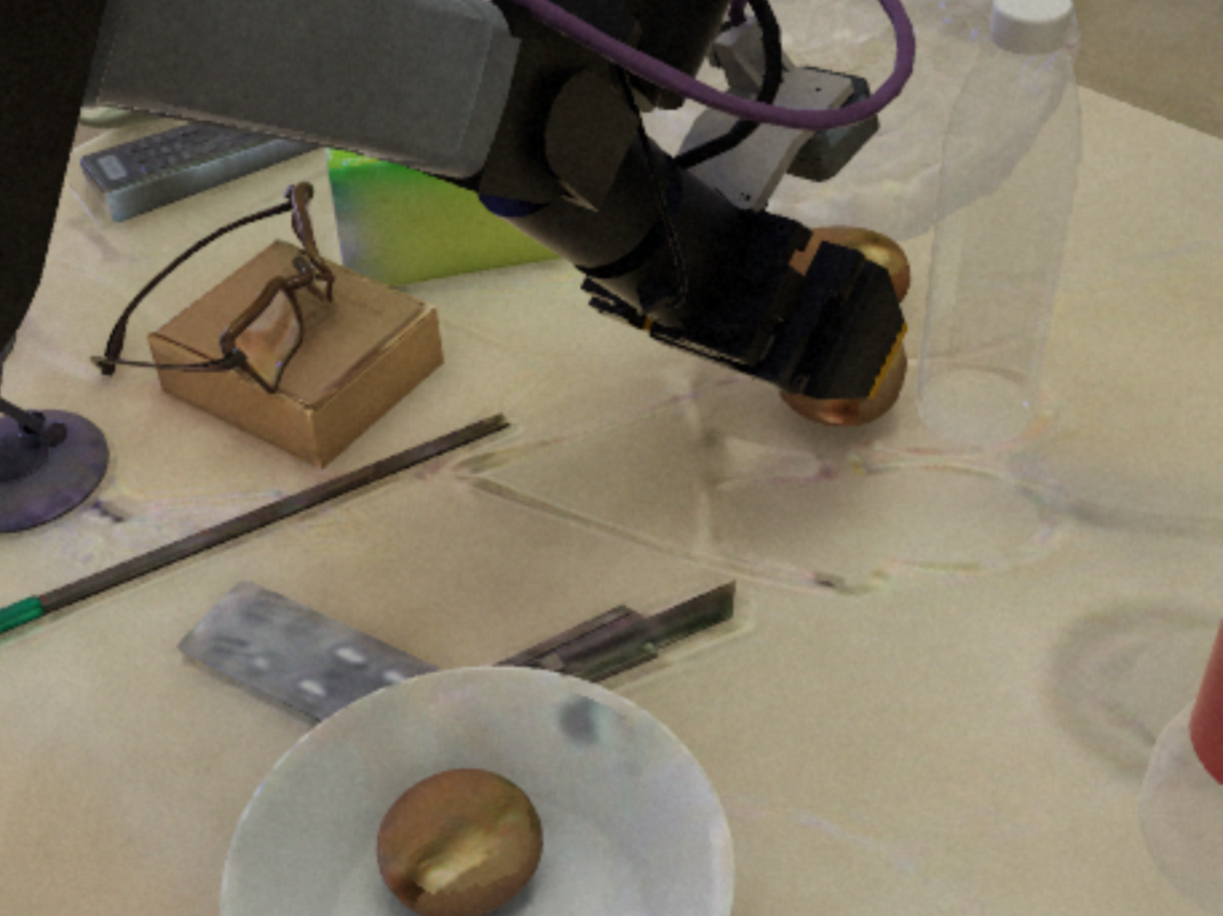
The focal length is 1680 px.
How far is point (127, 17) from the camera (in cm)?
38.6
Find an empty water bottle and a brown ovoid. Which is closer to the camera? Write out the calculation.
Empty water bottle: pixel (1015, 282), depth ≈ 70.4 cm
Brown ovoid: pixel (464, 858), depth ≈ 58.4 cm
Comparison: 58.4 < 70.4
Closer to the camera: brown ovoid
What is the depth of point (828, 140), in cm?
68.0
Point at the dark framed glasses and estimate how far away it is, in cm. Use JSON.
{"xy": [244, 341], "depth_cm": 76.3}
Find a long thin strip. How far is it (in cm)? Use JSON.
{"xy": [317, 494], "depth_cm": 77.8}
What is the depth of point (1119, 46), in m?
1.855
